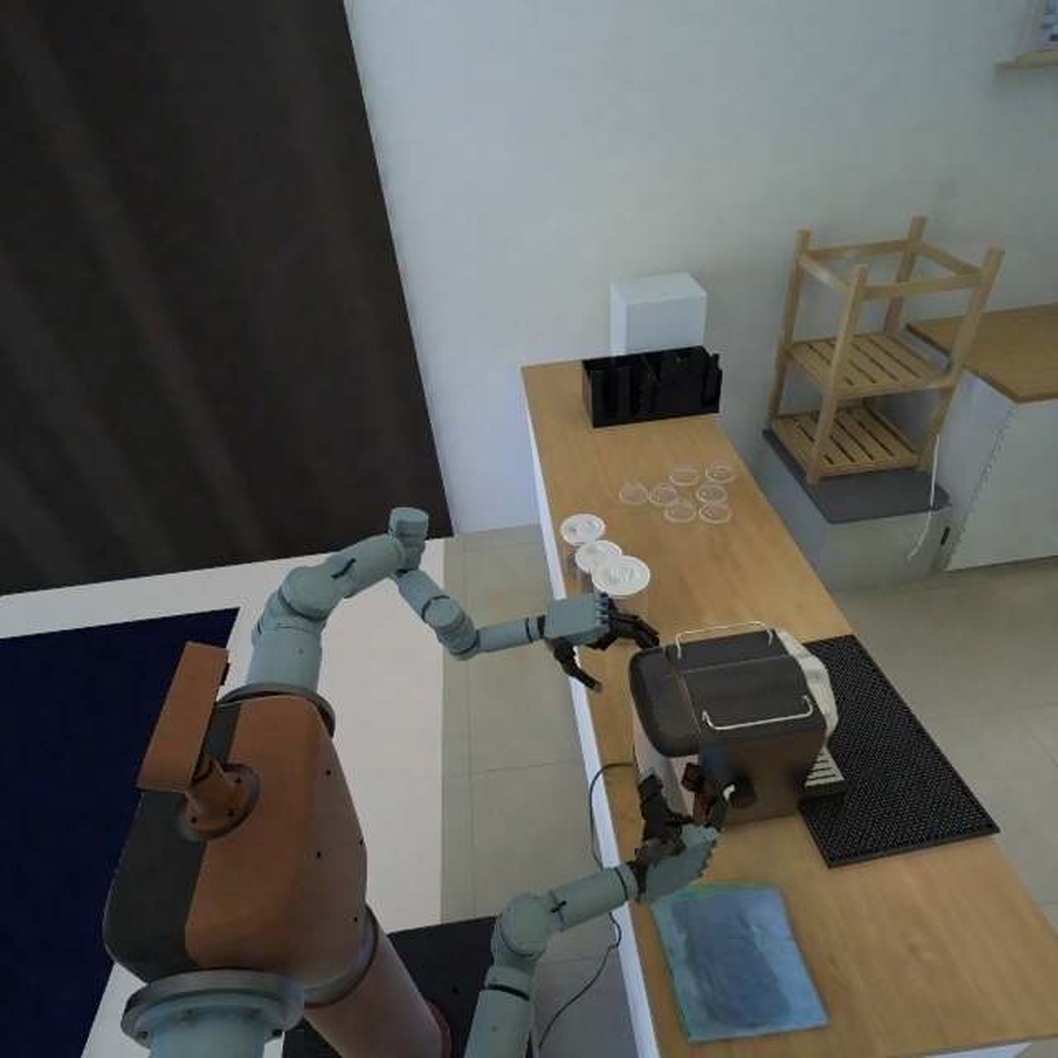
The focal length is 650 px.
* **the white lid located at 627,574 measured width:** 0.12 meters
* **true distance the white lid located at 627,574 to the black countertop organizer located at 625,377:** 0.92 meters
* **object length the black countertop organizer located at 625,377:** 0.47 meters
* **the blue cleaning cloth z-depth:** 0.96 meters
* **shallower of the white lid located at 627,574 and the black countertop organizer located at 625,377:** the white lid
